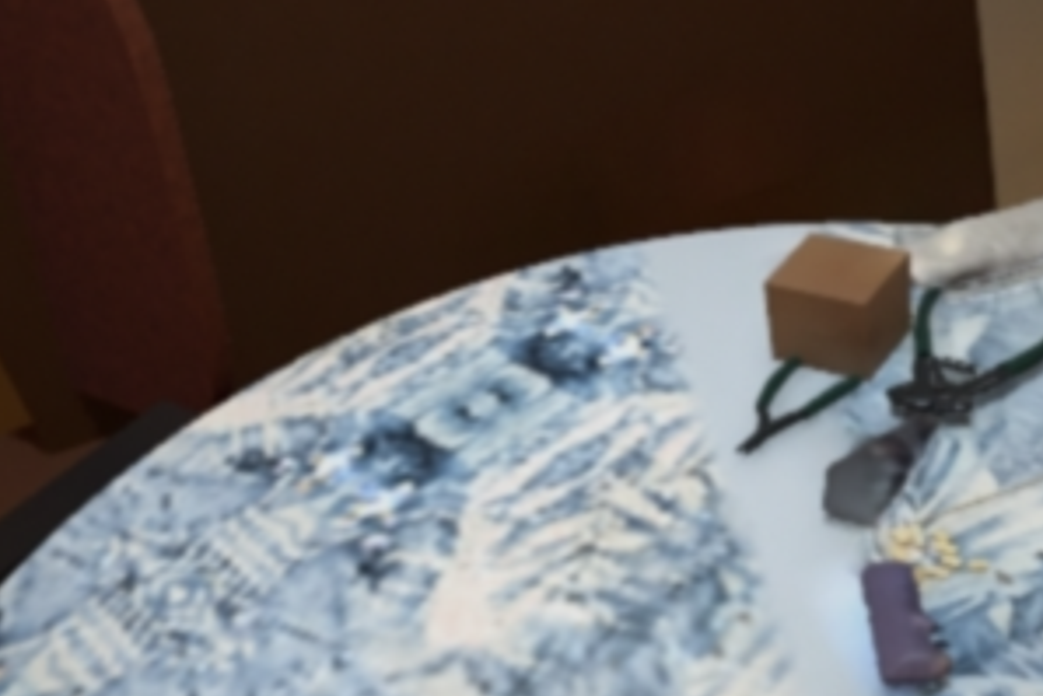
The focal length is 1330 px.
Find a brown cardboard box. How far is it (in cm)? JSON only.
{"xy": [827, 320], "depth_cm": 107.4}
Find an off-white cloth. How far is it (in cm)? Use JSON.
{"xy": [967, 271], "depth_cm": 115.7}
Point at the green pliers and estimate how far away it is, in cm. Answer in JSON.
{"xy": [925, 361], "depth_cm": 107.0}
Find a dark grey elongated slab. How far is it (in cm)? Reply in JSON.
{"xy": [890, 456], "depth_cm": 99.1}
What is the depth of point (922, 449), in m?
0.995
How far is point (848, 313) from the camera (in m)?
1.057
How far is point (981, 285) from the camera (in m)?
1.167
